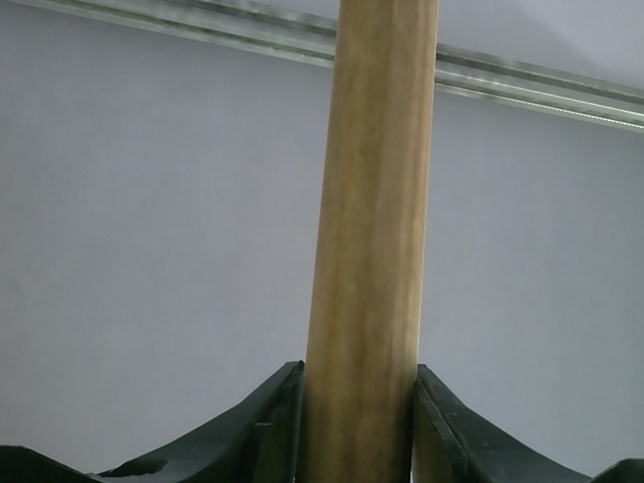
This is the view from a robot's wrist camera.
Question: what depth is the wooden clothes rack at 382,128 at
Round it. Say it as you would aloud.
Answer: thirteen centimetres

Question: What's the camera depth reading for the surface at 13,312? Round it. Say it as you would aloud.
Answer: thirty-nine centimetres

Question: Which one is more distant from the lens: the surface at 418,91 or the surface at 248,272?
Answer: the surface at 248,272

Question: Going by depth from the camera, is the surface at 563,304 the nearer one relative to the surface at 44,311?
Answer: no

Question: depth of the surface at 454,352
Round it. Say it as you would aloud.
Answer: forty-two centimetres

